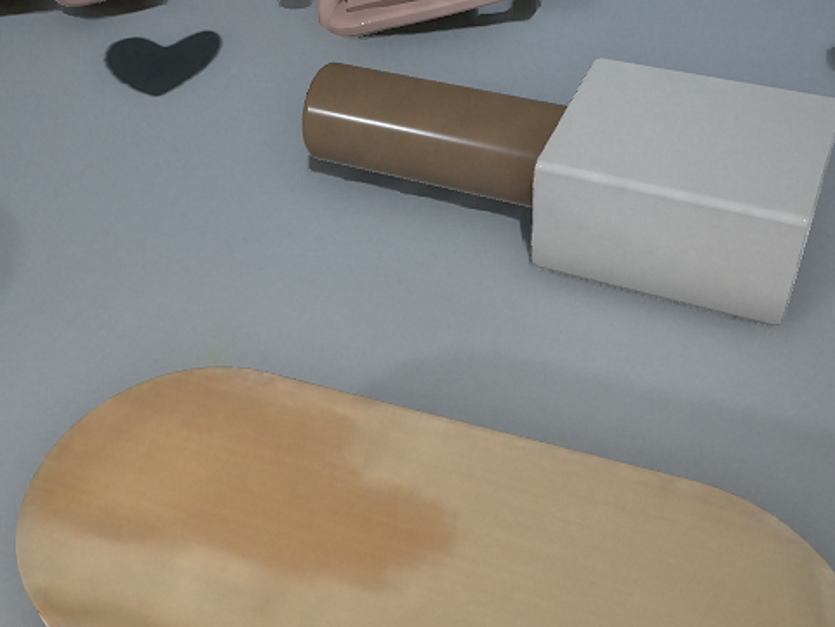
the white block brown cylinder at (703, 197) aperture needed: 4 cm
